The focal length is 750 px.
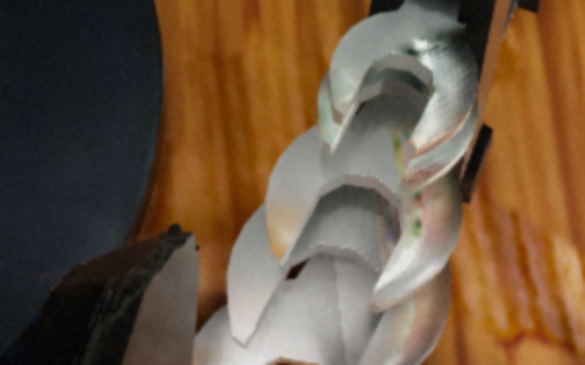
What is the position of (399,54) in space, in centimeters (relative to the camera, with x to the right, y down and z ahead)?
(1.5, -1.7, 10.4)

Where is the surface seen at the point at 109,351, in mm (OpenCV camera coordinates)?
(-17, 16, 71)

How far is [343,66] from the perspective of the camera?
0.103 m

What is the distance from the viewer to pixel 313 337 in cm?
13.6

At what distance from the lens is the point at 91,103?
0.156 m

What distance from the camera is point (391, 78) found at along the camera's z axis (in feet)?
0.364

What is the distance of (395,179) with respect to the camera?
0.122m

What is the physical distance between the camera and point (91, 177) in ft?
0.492

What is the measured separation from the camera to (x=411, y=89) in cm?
11.1

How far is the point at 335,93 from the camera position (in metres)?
0.101

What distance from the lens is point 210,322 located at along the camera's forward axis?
138 millimetres

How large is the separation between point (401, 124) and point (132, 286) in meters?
0.061

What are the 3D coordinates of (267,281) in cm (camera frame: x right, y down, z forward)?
(-0.4, 1.8, 13.2)
